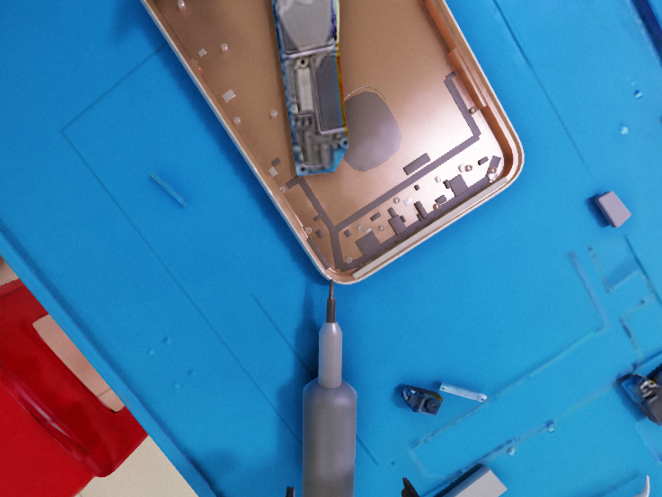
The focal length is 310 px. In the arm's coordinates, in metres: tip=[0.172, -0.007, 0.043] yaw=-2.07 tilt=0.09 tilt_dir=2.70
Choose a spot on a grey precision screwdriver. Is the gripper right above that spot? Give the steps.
Grey precision screwdriver: at (320, 448)
Where the gripper would land: (342, 468)
Offset right in the image ≈ -0.007 m
Offset up in the image ≈ 0.007 m
Image right, in the arm's axes = (cos(yaw), sin(yaw)) = (cos(-2.07), sin(-2.07)) = (-0.479, -0.878)
Image up, in the arm's axes = (-sin(yaw), cos(yaw)) = (0.878, -0.479)
Move = offset right × image right + offset up × image up = -0.007 × (-0.479, -0.878) + 0.007 × (0.878, -0.479) = (0.009, 0.003) m
Target = tip + move = (0.172, -0.007) + (0.009, 0.003) = (0.181, -0.004) m
Length of the move = √(0.009² + 0.003²) = 0.009 m
Lined up (within 0.02 m)? 0.009 < 0.02, so yes
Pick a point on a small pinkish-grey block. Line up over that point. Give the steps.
Small pinkish-grey block: at (610, 201)
Where the gripper would land: (342, 468)
Offset right in the image ≈ 0.091 m
Offset up in the image ≈ 0.085 m
Image right, in the arm's axes = (cos(yaw), sin(yaw)) = (cos(-2.07), sin(-2.07)) = (-0.479, -0.878)
Image up, in the arm's axes = (-sin(yaw), cos(yaw)) = (0.878, -0.479)
Move = offset right × image right + offset up × image up = 0.091 × (-0.479, -0.878) + 0.085 × (0.878, -0.479) = (0.031, -0.121) m
Target = tip + move = (0.172, -0.007) + (0.031, -0.121) = (0.203, -0.128) m
Length of the move = √(0.031² + (-0.121)²) = 0.125 m
Lined up already (within 0.02 m)? 0.125 ≥ 0.02, so no
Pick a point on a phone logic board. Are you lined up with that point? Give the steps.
Phone logic board: at (320, 68)
Where the gripper would land: (342, 468)
Offset right in the image ≈ -0.007 m
Offset up in the image ≈ 0.124 m
Image right, in the arm's axes = (cos(yaw), sin(yaw)) = (cos(-2.07), sin(-2.07)) = (-0.479, -0.878)
Image up, in the arm's axes = (-sin(yaw), cos(yaw)) = (0.878, -0.479)
Move = offset right × image right + offset up × image up = -0.007 × (-0.479, -0.878) + 0.124 × (0.878, -0.479) = (0.112, -0.053) m
Target = tip + move = (0.172, -0.007) + (0.112, -0.053) = (0.284, -0.060) m
Length of the move = √(0.112² + (-0.053)²) = 0.124 m
Lined up (within 0.02 m)? 0.124 ≥ 0.02, so no
